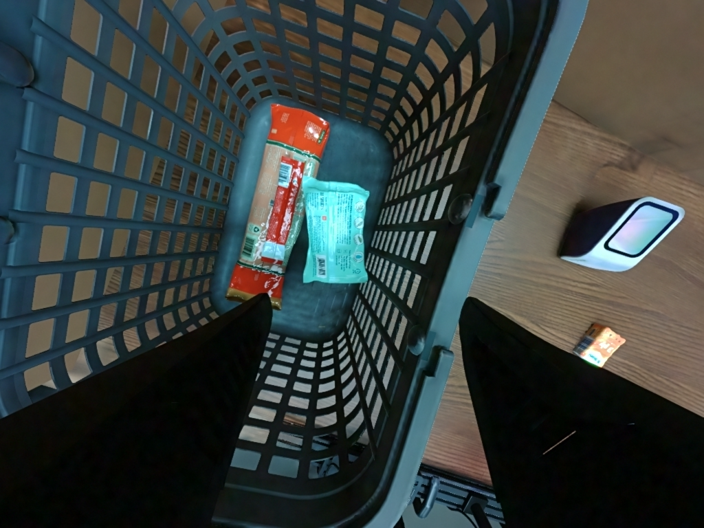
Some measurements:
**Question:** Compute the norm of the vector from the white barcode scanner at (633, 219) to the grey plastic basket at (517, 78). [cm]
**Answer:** 45.5

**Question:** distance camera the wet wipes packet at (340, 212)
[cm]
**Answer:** 25.8

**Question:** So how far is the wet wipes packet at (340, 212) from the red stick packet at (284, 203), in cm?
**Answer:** 10.5

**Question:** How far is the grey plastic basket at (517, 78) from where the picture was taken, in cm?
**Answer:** 12.6

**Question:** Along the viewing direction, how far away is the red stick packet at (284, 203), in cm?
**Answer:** 31.7

